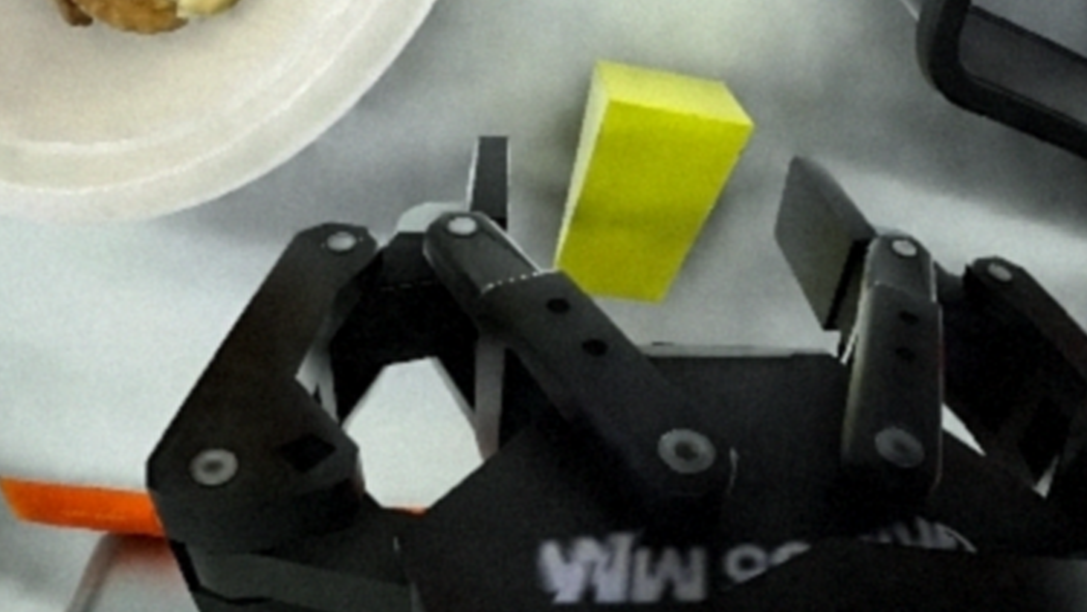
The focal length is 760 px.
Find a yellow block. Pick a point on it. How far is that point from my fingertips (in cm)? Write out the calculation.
Where the fingertips would meet: pixel (643, 175), depth ≈ 16.8 cm
Yellow block: pixel (636, 123), depth ≈ 14.5 cm
Ahead = object depth - fingertip depth = 14.5 - 16.8 = -2.3 cm
Right of the fingertips ≈ -0.7 cm
Down from the fingertips ≈ -0.7 cm
Distance = √(ahead² + right² + down²) = √((-2.3)² + (-0.7)² + (-0.7)²) = 2.5 cm
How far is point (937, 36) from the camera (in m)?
0.104
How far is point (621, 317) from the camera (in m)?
0.199
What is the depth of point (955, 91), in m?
0.108
